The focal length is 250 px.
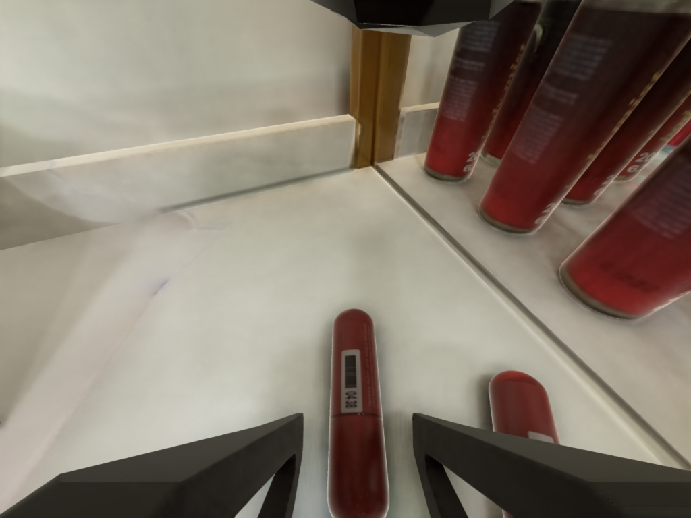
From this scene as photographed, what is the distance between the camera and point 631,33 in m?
0.107

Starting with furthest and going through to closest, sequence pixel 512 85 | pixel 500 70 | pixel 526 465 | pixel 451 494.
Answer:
1. pixel 512 85
2. pixel 500 70
3. pixel 451 494
4. pixel 526 465

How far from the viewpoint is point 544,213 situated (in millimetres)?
176

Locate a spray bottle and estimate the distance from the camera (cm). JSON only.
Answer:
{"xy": [586, 84], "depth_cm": 12.3}

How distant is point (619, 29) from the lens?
0.356ft

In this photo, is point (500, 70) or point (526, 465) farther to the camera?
point (500, 70)

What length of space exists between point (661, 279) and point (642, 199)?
0.129ft

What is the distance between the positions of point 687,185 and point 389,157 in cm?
20.7

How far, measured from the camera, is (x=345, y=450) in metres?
0.088

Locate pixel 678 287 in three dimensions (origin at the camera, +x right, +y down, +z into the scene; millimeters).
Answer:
(159, 14, 119)

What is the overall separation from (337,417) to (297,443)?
0.018 metres

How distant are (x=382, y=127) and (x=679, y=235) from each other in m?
0.209

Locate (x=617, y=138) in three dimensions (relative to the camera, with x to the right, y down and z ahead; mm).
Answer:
(192, -85, 176)

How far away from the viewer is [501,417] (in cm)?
9.9

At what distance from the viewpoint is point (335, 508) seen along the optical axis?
80 millimetres

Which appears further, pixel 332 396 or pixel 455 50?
pixel 455 50

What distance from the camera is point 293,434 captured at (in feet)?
0.257

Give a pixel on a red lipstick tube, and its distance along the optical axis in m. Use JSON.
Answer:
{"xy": [348, 415], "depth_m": 0.094}

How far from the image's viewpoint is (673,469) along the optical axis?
0.034 metres
